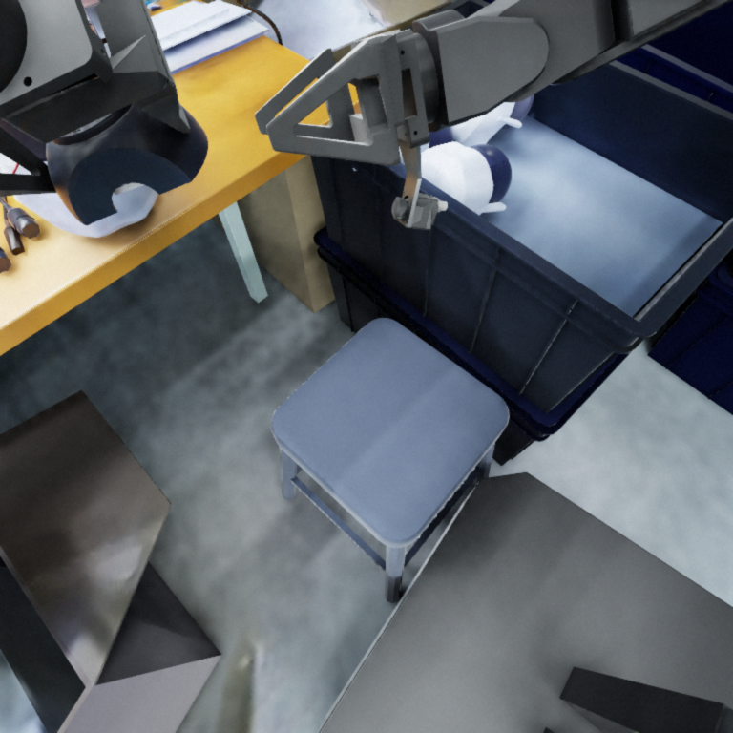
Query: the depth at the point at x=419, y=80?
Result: Approx. 28.9 centimeters.
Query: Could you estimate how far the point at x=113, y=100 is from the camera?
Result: Approx. 21.2 centimeters.
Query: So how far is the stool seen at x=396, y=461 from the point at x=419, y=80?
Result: Approx. 48.5 centimeters.
